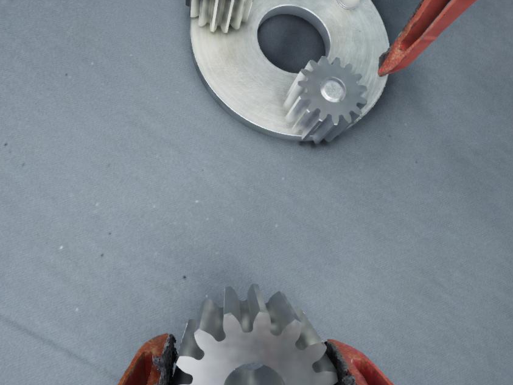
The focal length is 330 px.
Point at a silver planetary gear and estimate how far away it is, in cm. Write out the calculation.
Pixel: (293, 344)
Edge pixels: (173, 374), (338, 374)
Size in pixels = 338 − 173 = 165 px
True size ≈ 4.2 cm
Depth = focal length × true size / size in pixels = 330 × 4.2 / 165 = 8.4 cm
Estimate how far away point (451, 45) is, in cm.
24.6
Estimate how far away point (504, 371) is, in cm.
20.9
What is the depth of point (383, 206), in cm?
21.6
